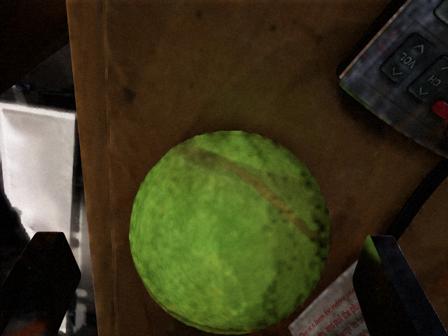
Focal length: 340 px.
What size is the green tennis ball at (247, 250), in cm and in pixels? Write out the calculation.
Physical span ≈ 5.4 cm
Edge pixels: (156, 162), (302, 303)
Span in the image = √((302 − 156)² + (303 − 162)²) = 203 px
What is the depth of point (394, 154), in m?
0.129
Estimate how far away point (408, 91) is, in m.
0.098
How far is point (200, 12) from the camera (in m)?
0.101
